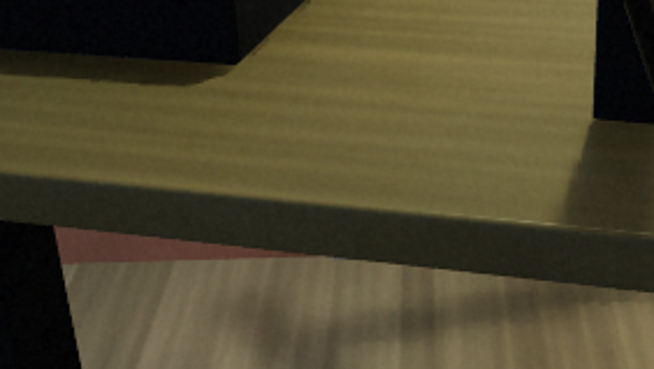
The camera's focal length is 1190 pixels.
Prompt: I'm wondering how far the point at [379, 251] is from the point at [451, 89]. Give it in centimeters. Format: JSON
Response: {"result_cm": 12.4}

Prompt: In three-dimensional space, how far apart are the point at [608, 254] and the point at [543, 82]? Give it in centimeters. Format: JSON
Response: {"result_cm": 14.7}

Prompt: What depth does the camera see the point at [497, 10] at? Give it in centimeters. Format: JSON
Response: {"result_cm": 66.8}

Prompt: What distance separates the point at [451, 89] from the camera? Give it in centimeters. Format: JSON
Response: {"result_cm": 57.3}

